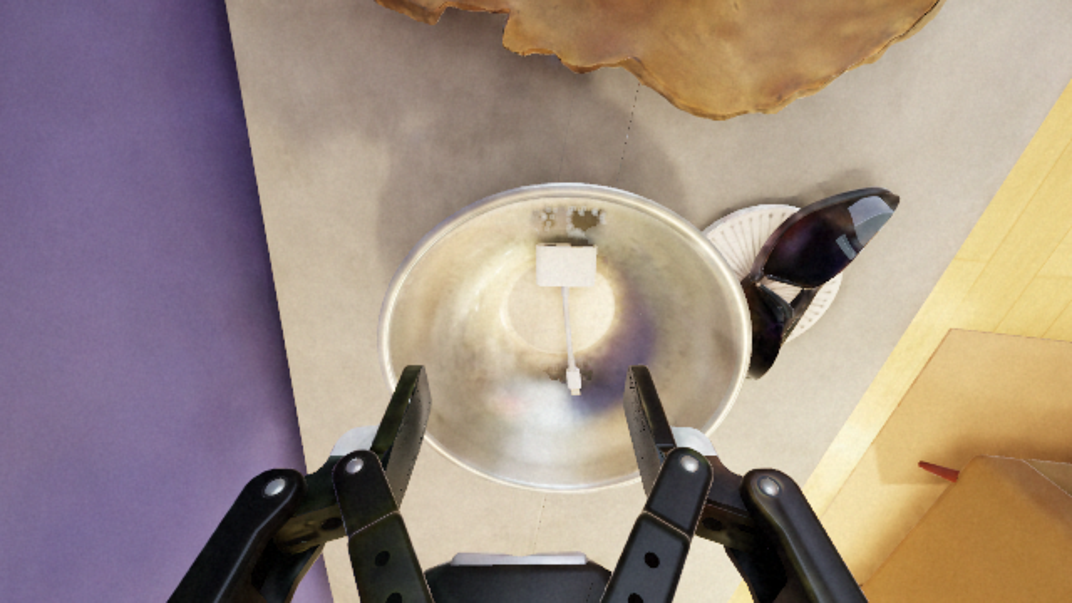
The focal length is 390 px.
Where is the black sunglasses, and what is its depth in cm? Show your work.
Pixel: (811, 233)
Opposite edges: (765, 242), (822, 287)
Apparent size = √((822 − 765)² + (287 − 242)²) = 73 px
Physical size ≈ 4.0 cm
Depth = focal length × physical size ÷ apparent size = 390 × 4.0 ÷ 73 = 21.4 cm
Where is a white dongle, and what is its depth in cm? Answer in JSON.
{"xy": [560, 258], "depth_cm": 24.3}
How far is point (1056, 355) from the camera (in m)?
1.12
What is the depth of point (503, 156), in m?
0.23
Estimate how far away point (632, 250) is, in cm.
24.2
